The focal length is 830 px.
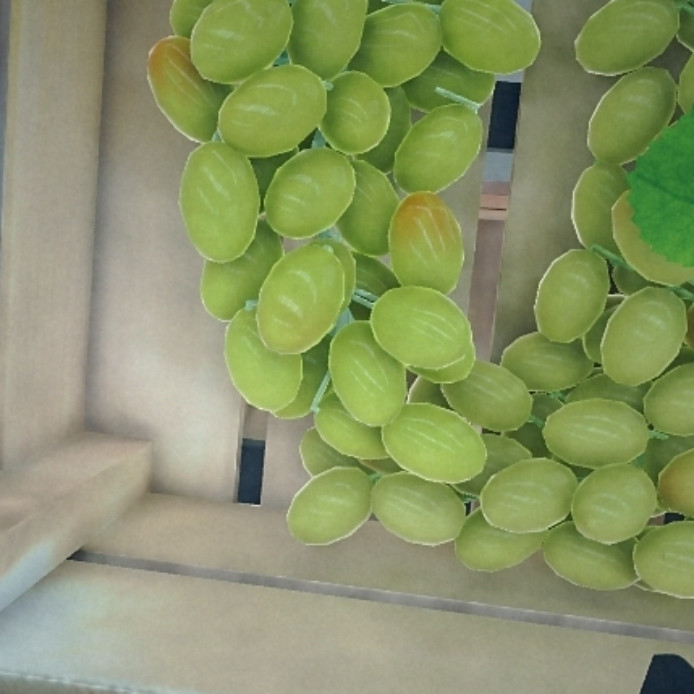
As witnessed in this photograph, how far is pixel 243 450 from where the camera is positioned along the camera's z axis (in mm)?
298

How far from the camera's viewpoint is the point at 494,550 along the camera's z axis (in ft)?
0.751

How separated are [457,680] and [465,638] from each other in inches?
0.87

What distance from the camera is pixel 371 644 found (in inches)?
7.63

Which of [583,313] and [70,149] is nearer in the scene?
[583,313]

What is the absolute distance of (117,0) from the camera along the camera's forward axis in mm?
279

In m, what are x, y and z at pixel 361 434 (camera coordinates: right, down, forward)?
(0.004, 0.023, 0.218)

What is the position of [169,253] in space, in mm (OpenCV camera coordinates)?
(-61, -32, 286)

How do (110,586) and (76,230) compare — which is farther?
(76,230)

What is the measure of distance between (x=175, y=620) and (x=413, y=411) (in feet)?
0.252

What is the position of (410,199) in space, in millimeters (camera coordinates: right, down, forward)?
(16, -37, 209)

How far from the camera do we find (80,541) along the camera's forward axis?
233mm

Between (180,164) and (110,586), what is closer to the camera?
(110,586)

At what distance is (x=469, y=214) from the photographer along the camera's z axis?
27.4 cm

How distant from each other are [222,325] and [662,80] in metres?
0.155

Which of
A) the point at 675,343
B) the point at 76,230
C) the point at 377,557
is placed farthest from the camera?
the point at 76,230

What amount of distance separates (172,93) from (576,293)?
4.66 inches

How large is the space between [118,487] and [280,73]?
0.140m

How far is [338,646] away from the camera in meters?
0.191

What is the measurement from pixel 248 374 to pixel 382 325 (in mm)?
35

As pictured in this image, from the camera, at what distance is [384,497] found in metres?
0.227

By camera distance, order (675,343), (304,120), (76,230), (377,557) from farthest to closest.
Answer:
(76,230)
(377,557)
(675,343)
(304,120)

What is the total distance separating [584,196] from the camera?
9.16 inches
